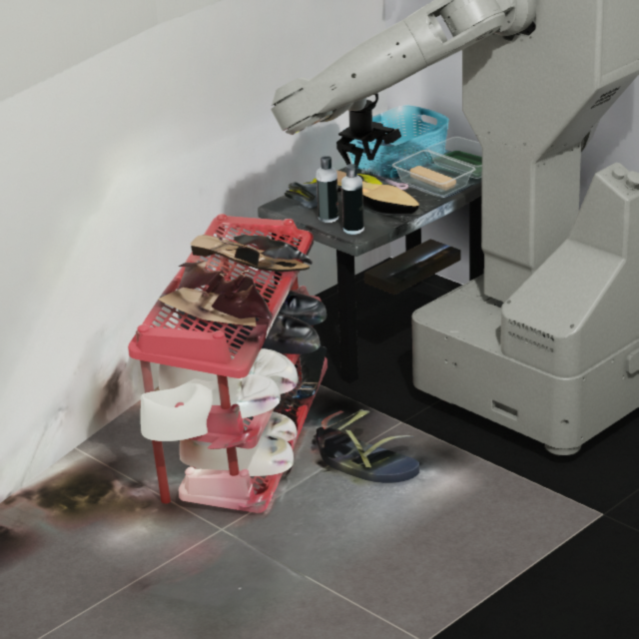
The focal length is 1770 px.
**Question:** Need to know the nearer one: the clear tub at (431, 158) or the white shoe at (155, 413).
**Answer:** The white shoe

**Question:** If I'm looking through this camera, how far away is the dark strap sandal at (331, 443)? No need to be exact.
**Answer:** 14 feet

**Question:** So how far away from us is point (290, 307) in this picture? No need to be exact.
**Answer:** 14 feet

